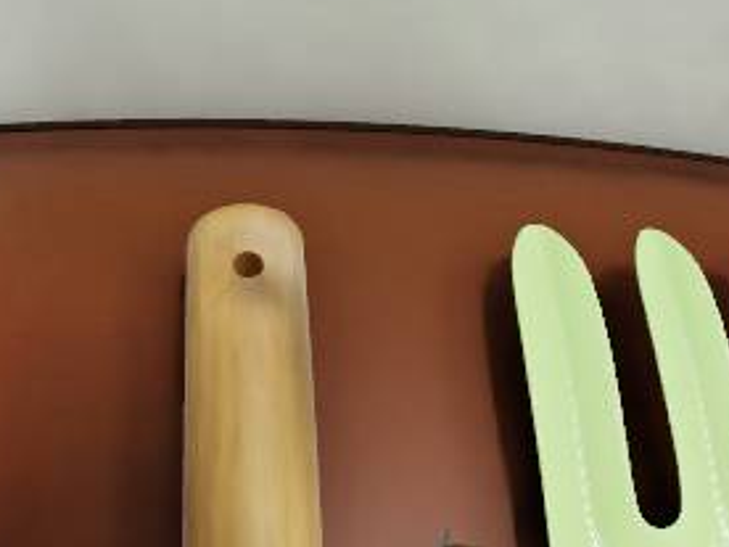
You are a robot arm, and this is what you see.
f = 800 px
1. Determine whether the green hand fork at <569, 326> or pixel <371, 96> is closer to the camera. Reply in plain English.
Checking the green hand fork at <569, 326> against pixel <371, 96>, the one with less depth is the green hand fork at <569, 326>.
2. Quick one: depth of pixel <661, 223>? Reply in plain English.
In camera coordinates, pixel <661, 223> has a depth of 7.5 inches.
3. Estimate, in the real 3D scene, the distance from the green hand fork at <569, 326> to pixel <371, 96>. Reply in plain English.
Measured point to point, the green hand fork at <569, 326> and pixel <371, 96> are 2.9 inches apart.
4. Which is nearer to us in this shot, pixel <173, 9> or pixel <133, 466>? Reply in plain English.
Between pixel <173, 9> and pixel <133, 466>, the one that comes first in depth is pixel <133, 466>.
